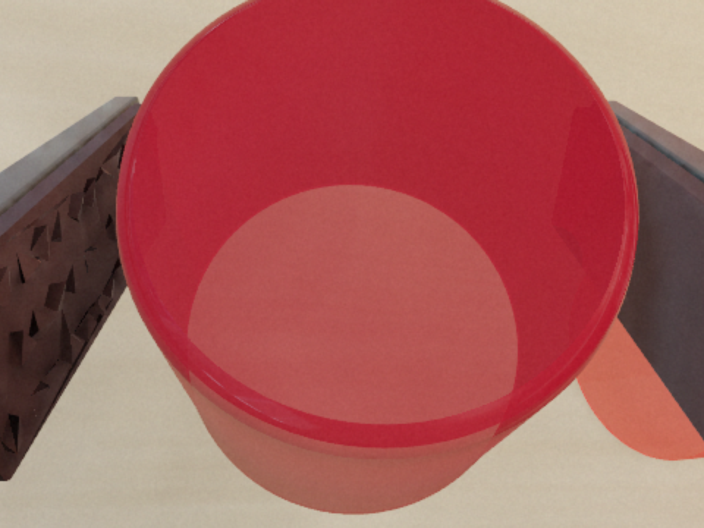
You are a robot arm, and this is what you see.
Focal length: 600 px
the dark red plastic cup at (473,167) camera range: 2.5in
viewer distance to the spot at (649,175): 2.7in
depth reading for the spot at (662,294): 2.6in
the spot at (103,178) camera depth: 2.7in
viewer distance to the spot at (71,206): 2.4in
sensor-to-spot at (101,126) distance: 3.0in
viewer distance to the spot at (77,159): 2.6in
